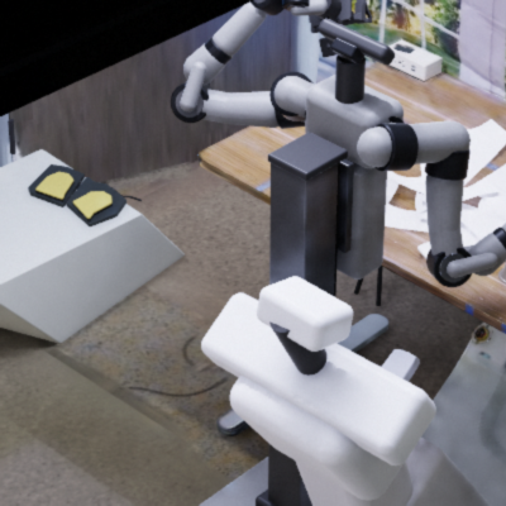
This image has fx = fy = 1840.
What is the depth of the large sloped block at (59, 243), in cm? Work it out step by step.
Physical size ≈ 53.1 cm
Edge pixels: (3, 165), (107, 311)
Apparent size = √((107 − 3)² + (311 − 165)²) = 179 px
Depth = focal length × physical size ÷ apparent size = 1840 × 53.1 ÷ 179 = 545.8 cm
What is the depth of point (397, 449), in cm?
365.7
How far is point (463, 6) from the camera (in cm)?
459.5
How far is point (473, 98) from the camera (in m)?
4.678
